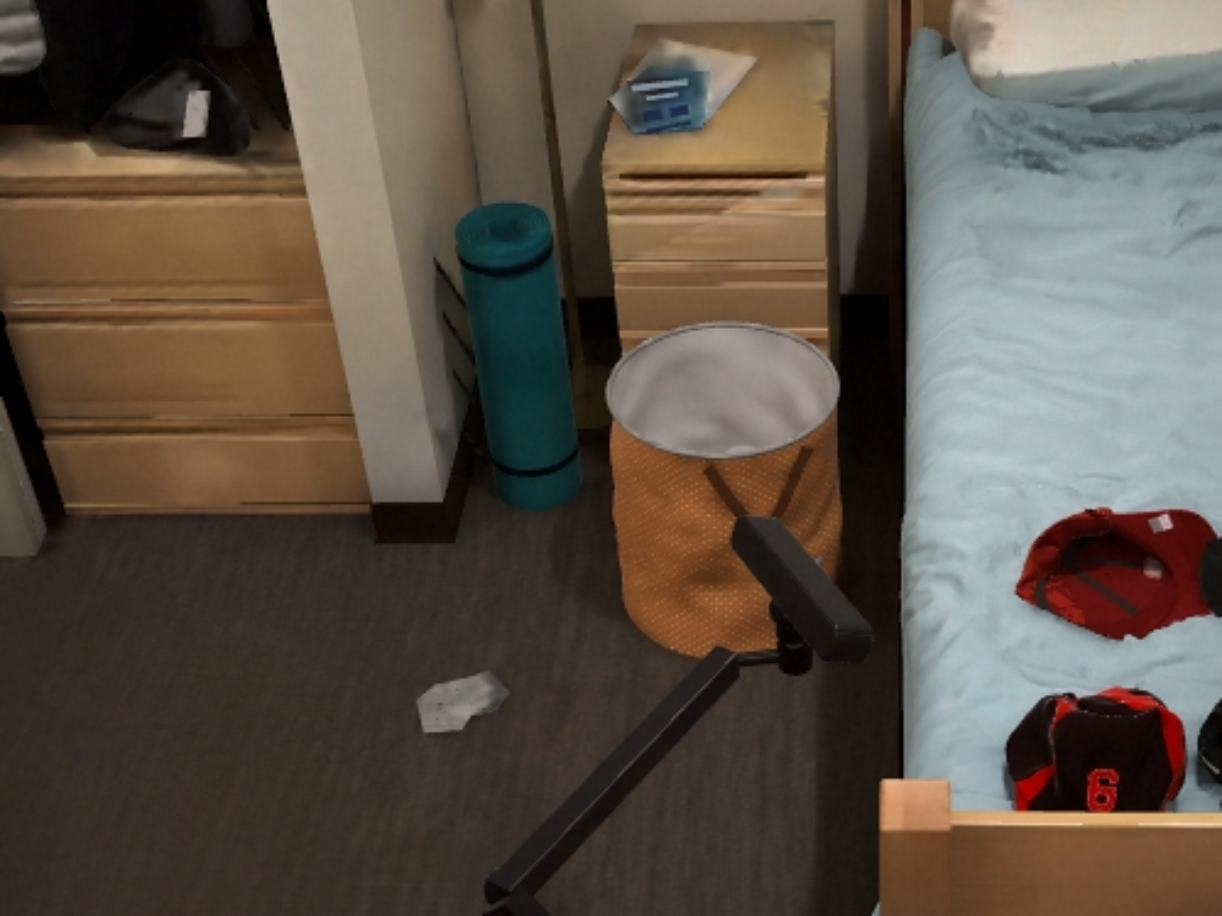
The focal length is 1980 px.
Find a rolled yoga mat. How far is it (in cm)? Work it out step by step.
Pixel: (535, 371)
Edge pixels: (499, 203), (537, 509)
Span in pixels = sqrt((537 - 499)^2 + (509 - 203)^2) = 308 px
Actual span ≈ 59.1 cm
Depth = focal length * actual span / span in pixels = 1980 * 59.1 / 308 = 379.9 cm
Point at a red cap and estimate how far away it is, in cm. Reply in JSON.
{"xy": [1071, 574], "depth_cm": 232.2}
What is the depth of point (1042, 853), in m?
1.827
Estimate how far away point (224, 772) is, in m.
3.229
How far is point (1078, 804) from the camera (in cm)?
195.8
